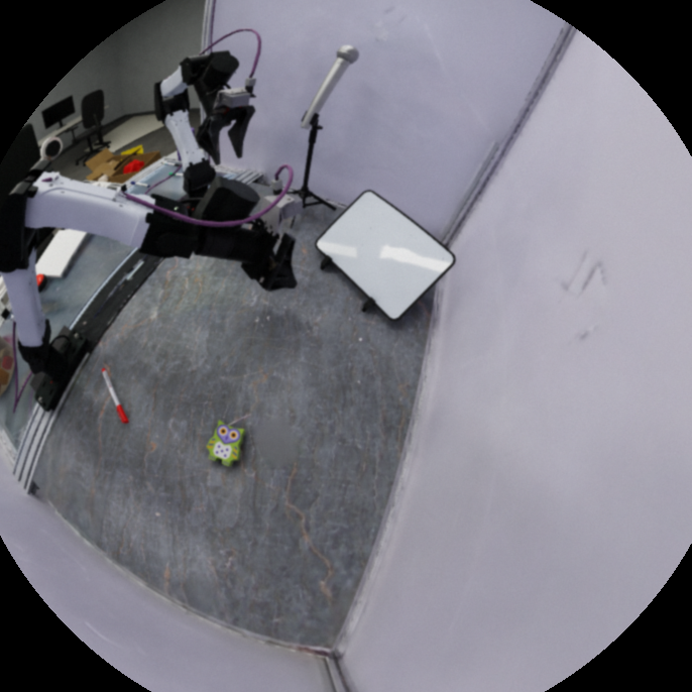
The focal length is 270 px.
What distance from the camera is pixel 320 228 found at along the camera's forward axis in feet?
2.44

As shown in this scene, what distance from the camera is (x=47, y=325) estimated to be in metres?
0.29

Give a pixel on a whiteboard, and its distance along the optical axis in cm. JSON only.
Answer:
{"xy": [392, 274], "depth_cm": 60.1}

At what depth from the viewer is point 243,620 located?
10.62 inches

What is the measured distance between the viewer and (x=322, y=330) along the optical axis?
0.58m

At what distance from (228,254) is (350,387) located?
0.33 metres

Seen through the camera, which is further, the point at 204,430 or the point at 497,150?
the point at 497,150

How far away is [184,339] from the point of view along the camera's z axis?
0.50 metres

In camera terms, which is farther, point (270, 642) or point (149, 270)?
point (149, 270)

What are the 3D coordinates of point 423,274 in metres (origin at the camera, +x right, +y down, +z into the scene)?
(0.172, -0.159, 0.578)

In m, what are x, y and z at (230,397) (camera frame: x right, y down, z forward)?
(-0.215, 0.096, 0.468)

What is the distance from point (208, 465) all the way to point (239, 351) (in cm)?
23.0

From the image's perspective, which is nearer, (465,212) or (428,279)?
(428,279)

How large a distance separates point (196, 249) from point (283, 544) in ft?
1.60

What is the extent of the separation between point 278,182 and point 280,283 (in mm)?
185

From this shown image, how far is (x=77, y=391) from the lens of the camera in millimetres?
379

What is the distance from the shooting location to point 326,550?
37.2cm

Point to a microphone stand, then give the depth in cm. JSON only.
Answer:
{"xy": [333, 77], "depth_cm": 40.9}

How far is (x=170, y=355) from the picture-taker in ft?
1.56

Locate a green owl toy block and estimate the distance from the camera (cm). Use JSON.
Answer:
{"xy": [227, 449], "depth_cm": 40.4}
